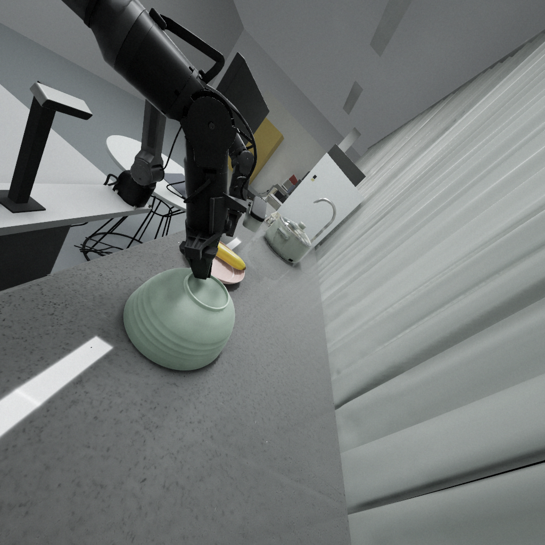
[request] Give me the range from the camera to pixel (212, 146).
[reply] About 0.240 m
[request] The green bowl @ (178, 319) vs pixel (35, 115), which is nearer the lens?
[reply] The green bowl @ (178, 319)
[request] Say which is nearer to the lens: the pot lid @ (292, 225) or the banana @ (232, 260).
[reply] The banana
